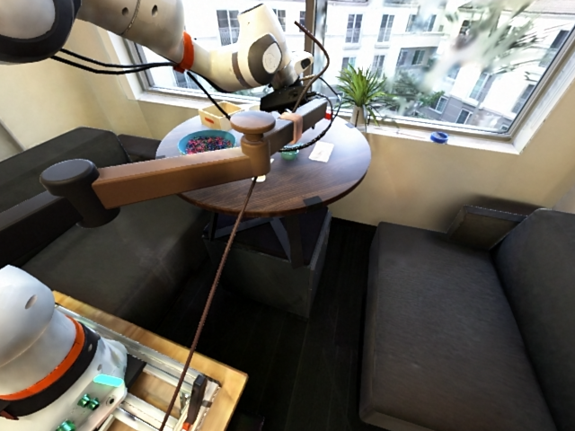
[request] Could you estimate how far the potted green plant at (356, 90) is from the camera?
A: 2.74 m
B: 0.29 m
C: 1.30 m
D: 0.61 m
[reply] C
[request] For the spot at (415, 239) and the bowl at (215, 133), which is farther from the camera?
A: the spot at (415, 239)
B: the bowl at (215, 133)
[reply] A
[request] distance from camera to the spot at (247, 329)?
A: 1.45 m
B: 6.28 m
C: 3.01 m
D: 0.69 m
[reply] A
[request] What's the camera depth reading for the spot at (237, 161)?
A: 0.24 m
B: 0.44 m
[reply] A
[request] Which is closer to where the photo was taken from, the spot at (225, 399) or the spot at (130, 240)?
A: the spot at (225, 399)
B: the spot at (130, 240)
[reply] A
